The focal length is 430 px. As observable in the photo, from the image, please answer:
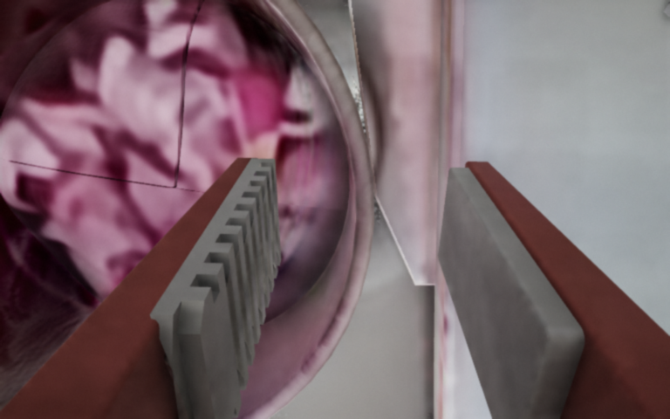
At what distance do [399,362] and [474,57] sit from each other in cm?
12.7

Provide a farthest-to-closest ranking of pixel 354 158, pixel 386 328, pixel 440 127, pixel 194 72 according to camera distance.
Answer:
pixel 386 328
pixel 440 127
pixel 194 72
pixel 354 158

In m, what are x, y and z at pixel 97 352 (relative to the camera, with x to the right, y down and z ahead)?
(-0.018, 0.011, 0.032)

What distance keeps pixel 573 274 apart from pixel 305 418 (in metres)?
0.179

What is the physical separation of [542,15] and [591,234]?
0.076 meters

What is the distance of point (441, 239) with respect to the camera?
76mm

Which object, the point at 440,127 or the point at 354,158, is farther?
the point at 440,127

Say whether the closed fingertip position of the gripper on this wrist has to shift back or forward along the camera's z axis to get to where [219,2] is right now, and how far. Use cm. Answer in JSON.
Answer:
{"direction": "forward", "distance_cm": 4.9}

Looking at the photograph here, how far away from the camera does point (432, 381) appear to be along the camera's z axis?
18.8cm

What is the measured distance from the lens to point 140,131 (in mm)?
124

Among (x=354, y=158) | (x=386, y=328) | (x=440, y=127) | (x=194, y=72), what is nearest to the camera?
(x=354, y=158)

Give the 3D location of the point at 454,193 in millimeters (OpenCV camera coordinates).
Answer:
(19, -3, 68)

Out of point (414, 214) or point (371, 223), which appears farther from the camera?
point (414, 214)

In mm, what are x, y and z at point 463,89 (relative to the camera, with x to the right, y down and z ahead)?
(43, -40, 142)

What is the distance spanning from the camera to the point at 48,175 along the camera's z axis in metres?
0.126

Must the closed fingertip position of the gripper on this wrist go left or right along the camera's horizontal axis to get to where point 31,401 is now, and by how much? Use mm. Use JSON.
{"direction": "left", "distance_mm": 25}

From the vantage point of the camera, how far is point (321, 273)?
0.490ft

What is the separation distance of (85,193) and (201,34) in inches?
2.29

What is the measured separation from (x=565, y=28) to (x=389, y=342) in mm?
135

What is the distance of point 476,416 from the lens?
0.542 feet

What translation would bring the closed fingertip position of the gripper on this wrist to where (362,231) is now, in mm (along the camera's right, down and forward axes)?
(1, 4, 15)

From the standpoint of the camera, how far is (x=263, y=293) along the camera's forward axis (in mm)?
66

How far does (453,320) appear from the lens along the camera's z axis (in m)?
0.158

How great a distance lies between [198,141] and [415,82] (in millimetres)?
84

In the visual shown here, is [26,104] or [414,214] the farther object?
[414,214]

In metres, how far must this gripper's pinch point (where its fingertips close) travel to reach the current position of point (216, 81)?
0.072

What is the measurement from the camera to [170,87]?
12.1 cm
